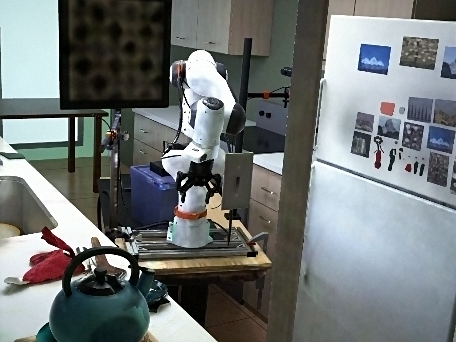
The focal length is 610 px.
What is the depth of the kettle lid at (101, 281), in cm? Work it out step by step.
Actual size ≈ 9.9 cm
Edge pixels: (76, 281), (124, 281)
Apparent size = 124 − 76 = 48 px
Depth = focal length × actual size / apparent size = 610 × 9.9 / 48 = 125.8 cm
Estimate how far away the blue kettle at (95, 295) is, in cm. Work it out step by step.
Actual size ≈ 18.0 cm
Edge pixels: (60, 291), (145, 301)
Apparent size = √((145 − 60)² + (301 − 291)²) = 86 px
Depth = focal length × actual size / apparent size = 610 × 18.0 / 86 = 127.7 cm
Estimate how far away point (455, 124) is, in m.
1.959
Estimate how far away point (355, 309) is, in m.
2.391
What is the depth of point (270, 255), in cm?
324.9
